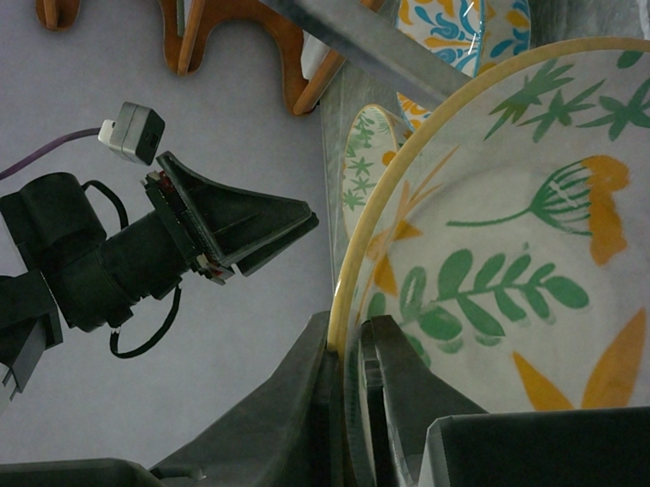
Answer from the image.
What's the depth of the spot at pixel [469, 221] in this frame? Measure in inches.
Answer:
7.0 inches
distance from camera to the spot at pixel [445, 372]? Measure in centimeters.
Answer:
17.8 centimeters
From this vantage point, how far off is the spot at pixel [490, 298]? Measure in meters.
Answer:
0.182 meters
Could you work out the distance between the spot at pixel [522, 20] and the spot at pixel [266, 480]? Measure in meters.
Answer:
0.402 meters
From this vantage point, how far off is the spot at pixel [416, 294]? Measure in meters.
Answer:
0.174 meters
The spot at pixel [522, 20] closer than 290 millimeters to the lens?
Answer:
No
